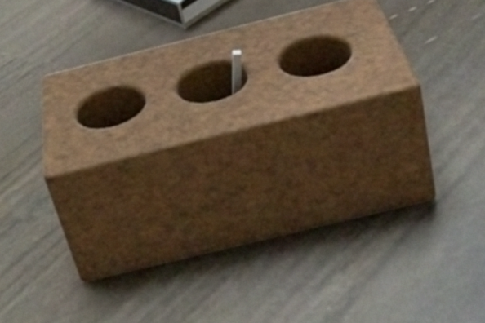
Query: Grasp planning: width of the brown block (meters)? Return JSON.
Result: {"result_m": 0.062}
Query: The brown block, length end to end (meters)? Return JSON.
Result: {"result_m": 0.099}
Query: So how far away from us is the brown block in this picture (meters)? Return JSON.
Result: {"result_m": 0.321}
